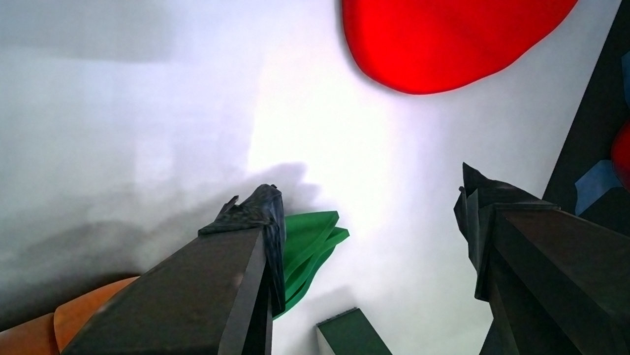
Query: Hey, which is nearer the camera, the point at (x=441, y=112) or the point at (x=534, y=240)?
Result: The point at (x=534, y=240) is nearer.
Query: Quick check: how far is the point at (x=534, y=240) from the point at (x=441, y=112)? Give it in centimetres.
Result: Roughly 13.3 centimetres.
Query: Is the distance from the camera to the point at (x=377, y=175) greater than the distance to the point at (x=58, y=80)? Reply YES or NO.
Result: YES
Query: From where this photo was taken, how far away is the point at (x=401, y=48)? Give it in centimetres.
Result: Its depth is about 19.4 centimetres.
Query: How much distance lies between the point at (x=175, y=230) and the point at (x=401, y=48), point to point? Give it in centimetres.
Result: Around 9.5 centimetres.
